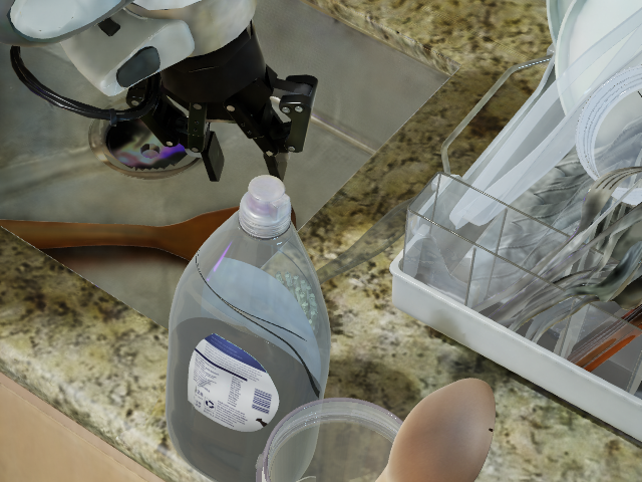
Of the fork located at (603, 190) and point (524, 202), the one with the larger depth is point (524, 202).
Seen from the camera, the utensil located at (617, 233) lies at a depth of 3.6 ft.
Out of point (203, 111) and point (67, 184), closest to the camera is point (203, 111).
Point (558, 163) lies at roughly 4.4 ft from the camera.
